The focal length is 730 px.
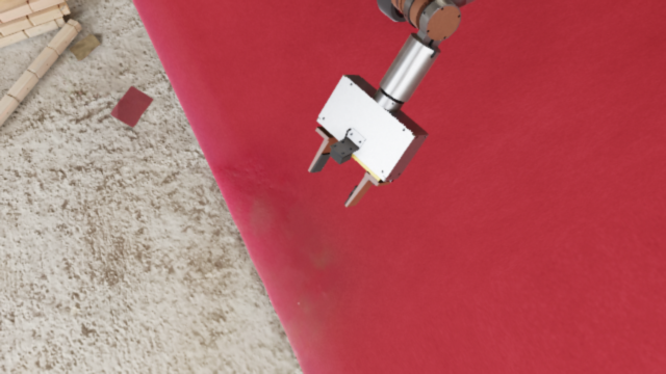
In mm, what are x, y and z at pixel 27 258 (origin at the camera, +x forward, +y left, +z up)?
(1447, 610, -142)

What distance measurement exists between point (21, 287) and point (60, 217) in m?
0.16

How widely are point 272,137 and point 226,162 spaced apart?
110 millimetres

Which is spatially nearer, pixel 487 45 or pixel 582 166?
pixel 582 166

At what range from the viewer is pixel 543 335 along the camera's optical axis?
4.287 ft

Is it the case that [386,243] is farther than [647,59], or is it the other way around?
[647,59]

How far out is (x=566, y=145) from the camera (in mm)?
1474

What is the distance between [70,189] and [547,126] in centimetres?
100.0

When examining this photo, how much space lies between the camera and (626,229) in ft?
4.55

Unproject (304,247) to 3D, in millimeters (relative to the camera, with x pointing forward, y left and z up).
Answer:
(1413, 56, -119)

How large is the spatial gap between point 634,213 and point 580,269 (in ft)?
0.54

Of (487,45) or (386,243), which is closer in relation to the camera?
(386,243)

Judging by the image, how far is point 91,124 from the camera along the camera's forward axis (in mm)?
1580

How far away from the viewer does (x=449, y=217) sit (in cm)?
142.1

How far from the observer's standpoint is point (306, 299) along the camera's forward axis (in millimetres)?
1365

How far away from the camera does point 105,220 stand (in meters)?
1.47

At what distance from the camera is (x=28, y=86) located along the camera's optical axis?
1.62m
